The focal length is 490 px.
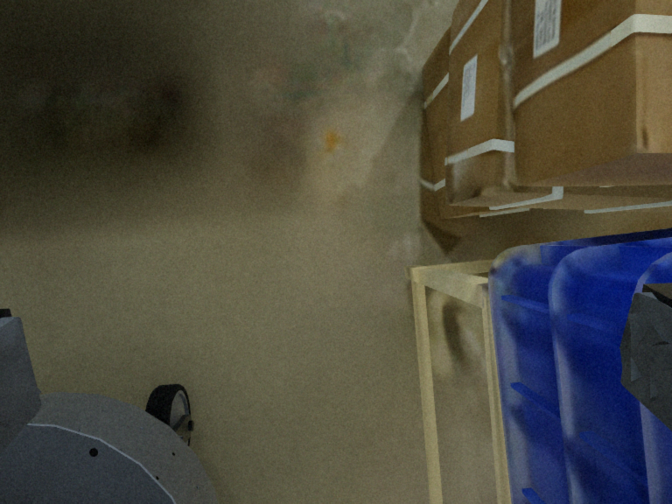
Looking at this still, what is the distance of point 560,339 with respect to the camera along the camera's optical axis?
36.6 cm

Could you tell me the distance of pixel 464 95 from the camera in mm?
727

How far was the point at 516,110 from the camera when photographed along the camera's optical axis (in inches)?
23.25

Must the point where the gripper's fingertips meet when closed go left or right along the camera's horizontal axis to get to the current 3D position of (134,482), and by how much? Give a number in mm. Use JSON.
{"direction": "left", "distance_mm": 295}

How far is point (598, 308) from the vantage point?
0.341 metres

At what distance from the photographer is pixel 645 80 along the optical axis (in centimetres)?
38.0

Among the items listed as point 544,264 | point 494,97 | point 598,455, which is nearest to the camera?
point 598,455

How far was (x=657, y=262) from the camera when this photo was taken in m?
0.271

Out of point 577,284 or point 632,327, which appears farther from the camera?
point 577,284

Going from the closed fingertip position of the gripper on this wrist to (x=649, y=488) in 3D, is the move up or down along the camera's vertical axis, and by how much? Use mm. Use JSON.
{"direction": "down", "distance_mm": 120}

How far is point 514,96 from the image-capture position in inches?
23.60

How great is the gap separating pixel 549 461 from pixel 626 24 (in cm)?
37.9

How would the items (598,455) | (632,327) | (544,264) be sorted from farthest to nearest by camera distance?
(544,264), (598,455), (632,327)

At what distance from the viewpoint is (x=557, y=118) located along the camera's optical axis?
0.490m

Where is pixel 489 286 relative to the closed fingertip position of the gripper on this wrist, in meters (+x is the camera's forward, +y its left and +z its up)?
(0.425, -0.157, -0.021)

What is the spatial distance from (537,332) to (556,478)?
0.131 meters

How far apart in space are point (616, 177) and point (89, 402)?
827 millimetres

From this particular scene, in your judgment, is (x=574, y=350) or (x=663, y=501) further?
(x=574, y=350)

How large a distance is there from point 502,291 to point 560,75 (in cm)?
22.2

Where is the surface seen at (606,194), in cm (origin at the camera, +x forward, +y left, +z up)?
(61.5, -34.3, 7.3)

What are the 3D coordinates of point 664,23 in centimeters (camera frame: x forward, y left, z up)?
(37.6, -25.4, 17.7)

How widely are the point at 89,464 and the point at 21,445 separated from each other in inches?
3.96

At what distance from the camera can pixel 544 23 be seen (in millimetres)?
511

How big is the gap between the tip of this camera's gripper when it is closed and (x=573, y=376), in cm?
35.5

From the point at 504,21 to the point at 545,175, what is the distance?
8.59 inches

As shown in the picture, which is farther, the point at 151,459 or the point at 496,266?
the point at 151,459

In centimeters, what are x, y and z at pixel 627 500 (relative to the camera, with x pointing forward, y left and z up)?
(33.2, -19.9, -17.0)
